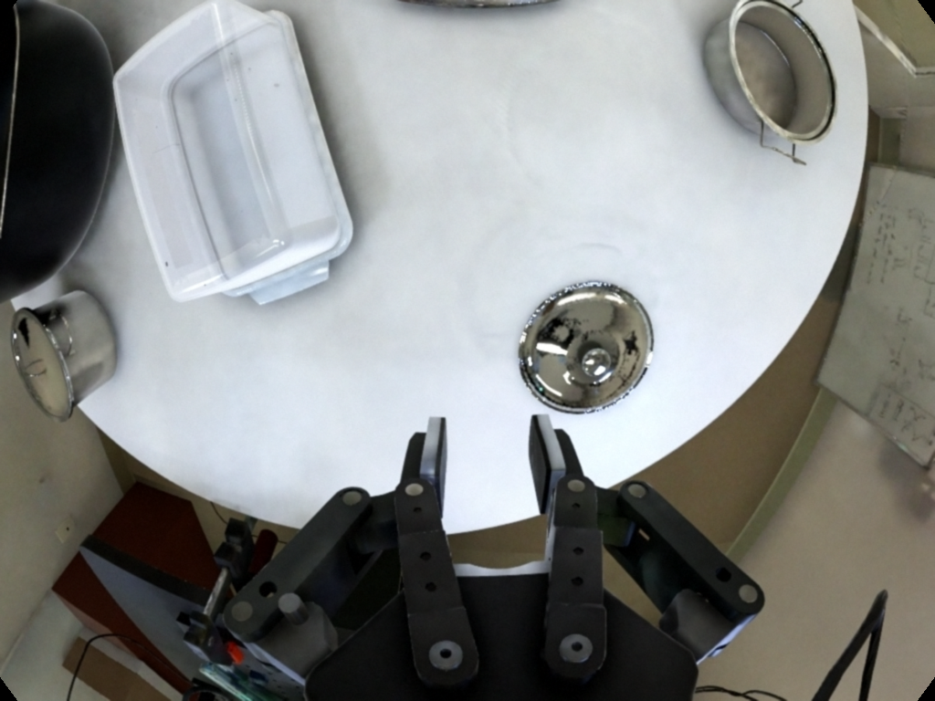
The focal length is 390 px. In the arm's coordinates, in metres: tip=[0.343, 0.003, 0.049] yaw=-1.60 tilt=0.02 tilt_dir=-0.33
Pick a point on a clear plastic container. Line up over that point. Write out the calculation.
Clear plastic container: pixel (251, 209)
Going straight down, the gripper lands at: (480, 345)
Gap right in the picture ≈ -0.097 m
Gap up in the picture ≈ 0.092 m
Picture right, in the arm's axes = (cos(yaw), sin(yaw)) = (cos(-1.60), sin(-1.60)) = (-0.029, -1.000)
Picture up, in the arm's axes = (-sin(yaw), cos(yaw)) = (1.000, -0.029)
Move = gap right * picture right + gap up * picture up = -0.097 * (-0.029, -1.000) + 0.092 * (1.000, -0.029) = (0.095, 0.094) m
New position = tip + move = (0.343, 0.003) + (0.095, 0.094) = (0.438, 0.097) m
Distance to move = sqrt(0.095^2 + 0.094^2) = 0.134 m
Lined up already (within 0.02 m)? 0.134 >= 0.02, so no
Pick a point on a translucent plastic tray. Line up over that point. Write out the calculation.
Translucent plastic tray: pixel (289, 284)
Going straight down, the gripper lands at: (480, 345)
Gap right in the picture ≈ -0.110 m
Gap up in the picture ≈ 0.047 m
Picture right, in the arm's axes = (cos(yaw), sin(yaw)) = (cos(-1.60), sin(-1.60)) = (-0.029, -1.000)
Picture up, in the arm's axes = (-sin(yaw), cos(yaw)) = (1.000, -0.029)
Move = gap right * picture right + gap up * picture up = -0.110 * (-0.029, -1.000) + 0.047 * (1.000, -0.029) = (0.050, 0.109) m
New position = tip + move = (0.343, 0.003) + (0.050, 0.109) = (0.393, 0.112) m
Distance to move = sqrt(0.050^2 + 0.109^2) = 0.120 m
Lined up already (within 0.02 m)? 0.120 >= 0.02, so no
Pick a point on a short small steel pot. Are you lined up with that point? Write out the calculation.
Short small steel pot: pixel (774, 73)
Going straight down, the gripper lands at: (480, 345)
Gap right in the picture ≈ 0.205 m
Gap up in the picture ≈ 0.205 m
Picture right, in the arm's axes = (cos(yaw), sin(yaw)) = (cos(-1.60), sin(-1.60)) = (-0.029, -1.000)
Picture up, in the arm's axes = (-sin(yaw), cos(yaw)) = (1.000, -0.029)
Move = gap right * picture right + gap up * picture up = 0.205 * (-0.029, -1.000) + 0.205 * (1.000, -0.029) = (0.199, -0.211) m
New position = tip + move = (0.343, 0.003) + (0.199, -0.211) = (0.542, -0.208) m
Distance to move = sqrt(0.199^2 + (-0.211)^2) = 0.290 m
Lined up (within 0.02 m)? 0.290 >= 0.02, so no
